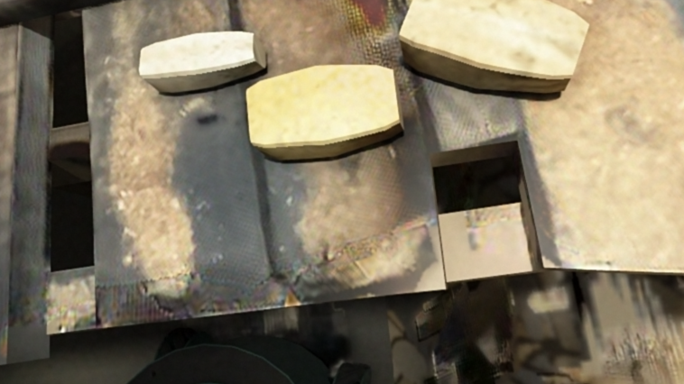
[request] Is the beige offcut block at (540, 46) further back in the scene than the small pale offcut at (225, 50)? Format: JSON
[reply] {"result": false}
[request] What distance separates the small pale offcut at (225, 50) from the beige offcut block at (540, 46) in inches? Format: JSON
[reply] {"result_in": 6}
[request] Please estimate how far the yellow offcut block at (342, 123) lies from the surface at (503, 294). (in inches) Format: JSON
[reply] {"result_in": 26}
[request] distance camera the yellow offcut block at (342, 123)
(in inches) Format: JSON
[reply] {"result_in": 8}
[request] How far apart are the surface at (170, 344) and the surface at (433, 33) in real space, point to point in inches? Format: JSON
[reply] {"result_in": 43}
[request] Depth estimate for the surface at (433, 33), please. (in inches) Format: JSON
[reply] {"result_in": 8}
